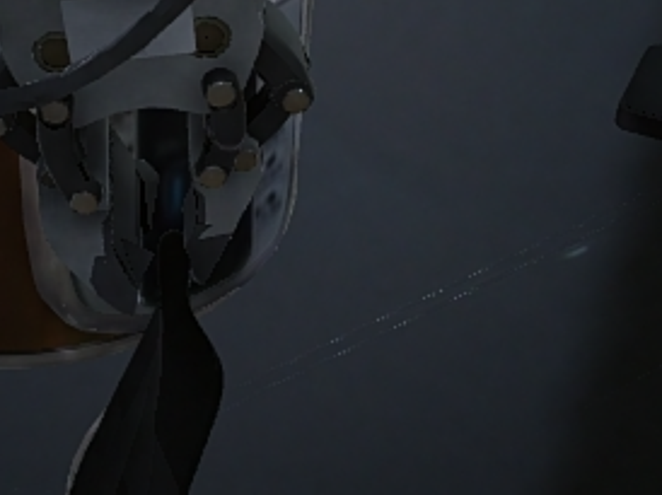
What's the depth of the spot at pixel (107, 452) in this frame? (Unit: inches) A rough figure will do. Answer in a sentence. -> Judging by eye, the spot at pixel (107, 452) is 21 inches from the camera.
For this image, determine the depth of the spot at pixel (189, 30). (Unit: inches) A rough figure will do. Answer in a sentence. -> The spot at pixel (189, 30) lies at roughly 15 inches from the camera.
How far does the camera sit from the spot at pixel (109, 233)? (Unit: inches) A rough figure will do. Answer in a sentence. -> The spot at pixel (109, 233) is at a depth of 16 inches.
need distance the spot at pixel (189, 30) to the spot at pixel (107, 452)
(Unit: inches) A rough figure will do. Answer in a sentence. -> The 3D distance between the spot at pixel (189, 30) and the spot at pixel (107, 452) comes to 8 inches.
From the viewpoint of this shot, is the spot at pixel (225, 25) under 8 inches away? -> no
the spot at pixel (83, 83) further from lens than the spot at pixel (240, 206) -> no
